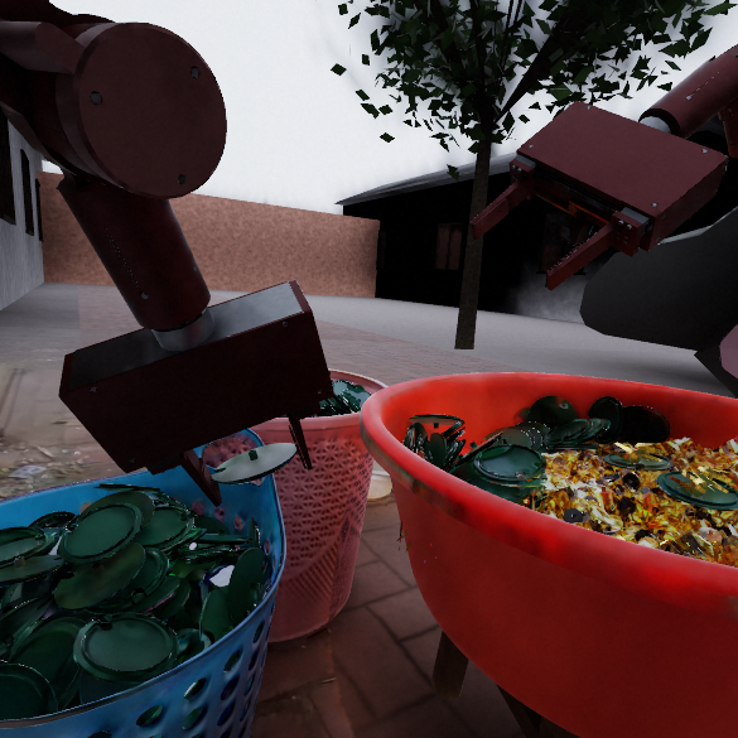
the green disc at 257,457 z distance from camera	415 millimeters
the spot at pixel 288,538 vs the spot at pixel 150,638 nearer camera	the spot at pixel 150,638
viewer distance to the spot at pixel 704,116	453 millimeters
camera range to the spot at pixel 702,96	446 millimeters
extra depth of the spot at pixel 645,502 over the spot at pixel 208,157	334 millimeters
